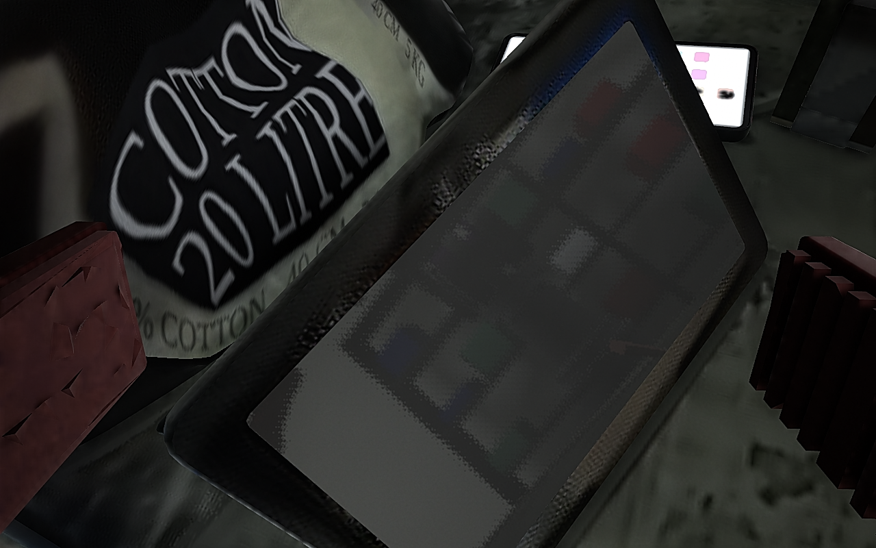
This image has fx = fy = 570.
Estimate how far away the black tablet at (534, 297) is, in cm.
23.8
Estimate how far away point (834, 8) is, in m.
0.28
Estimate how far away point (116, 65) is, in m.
0.24
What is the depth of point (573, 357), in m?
0.24
